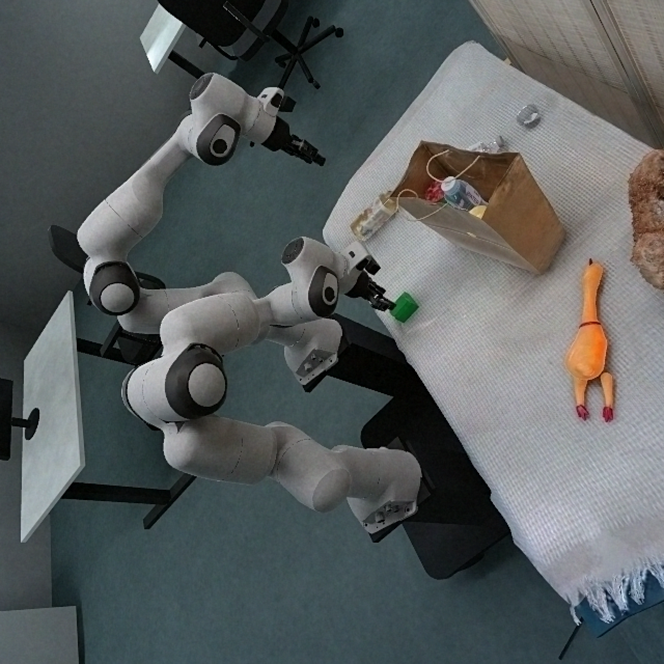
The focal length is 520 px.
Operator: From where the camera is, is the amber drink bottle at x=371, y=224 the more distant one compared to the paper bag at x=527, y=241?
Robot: yes
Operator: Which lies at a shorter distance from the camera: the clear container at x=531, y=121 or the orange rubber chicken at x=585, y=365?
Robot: the orange rubber chicken
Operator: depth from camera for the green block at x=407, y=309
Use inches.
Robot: 55.3 in
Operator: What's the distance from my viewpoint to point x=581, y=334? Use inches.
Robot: 41.4 in
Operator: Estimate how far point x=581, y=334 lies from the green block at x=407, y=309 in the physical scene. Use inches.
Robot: 18.4 in
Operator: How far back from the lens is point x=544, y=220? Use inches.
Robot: 44.0 in
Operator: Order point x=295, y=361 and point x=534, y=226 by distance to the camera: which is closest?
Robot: point x=534, y=226
